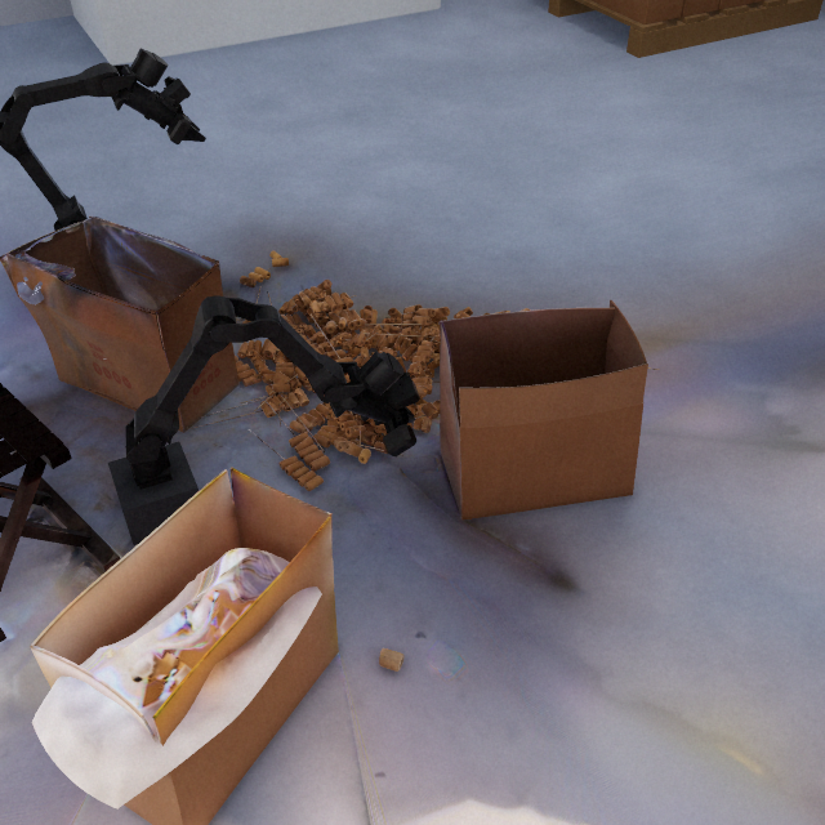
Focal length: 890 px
As the crow flies, the dark stand at x=36, y=436 to the open brown cardboard box at x=565, y=423 is 3 ft.
